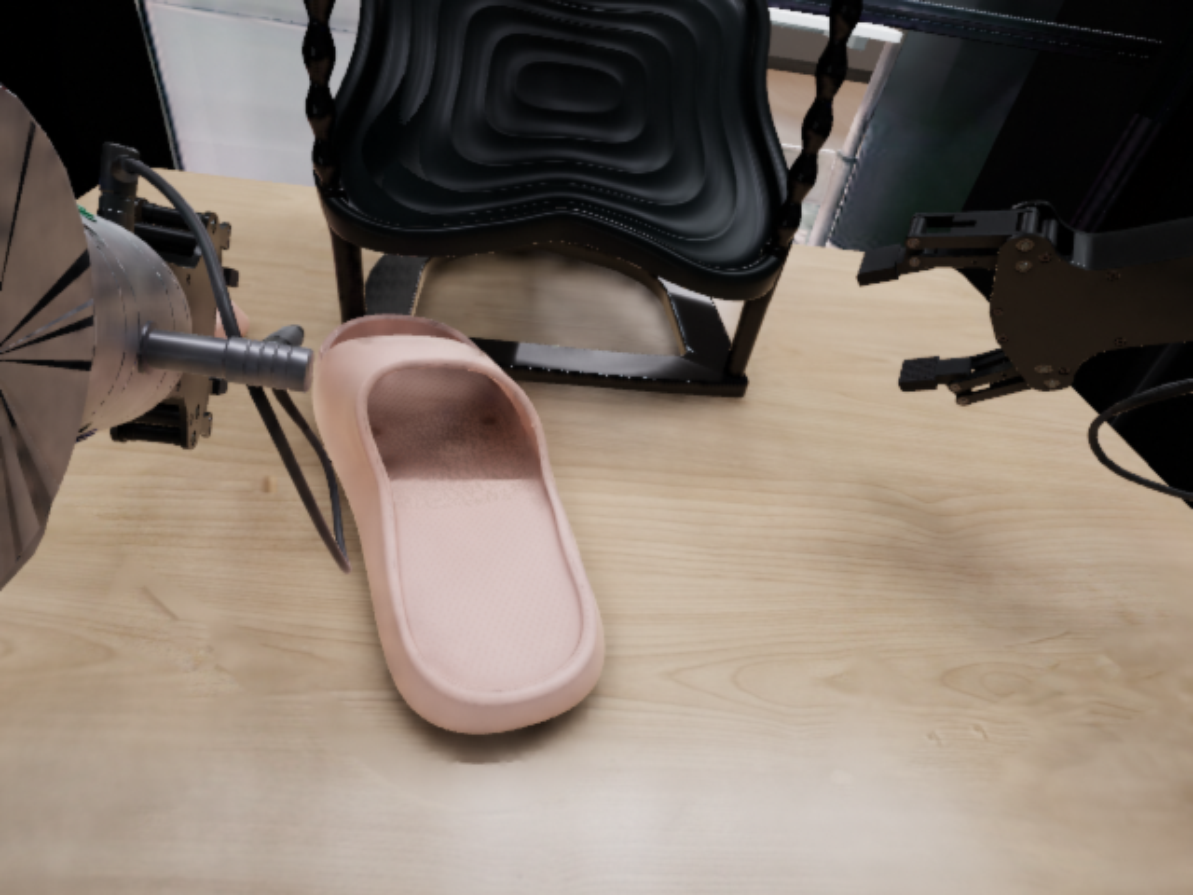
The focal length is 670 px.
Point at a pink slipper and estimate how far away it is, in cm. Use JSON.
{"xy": [478, 575], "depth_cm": 28.5}
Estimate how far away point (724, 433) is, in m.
0.425
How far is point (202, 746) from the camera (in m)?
0.241
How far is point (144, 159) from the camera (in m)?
1.385
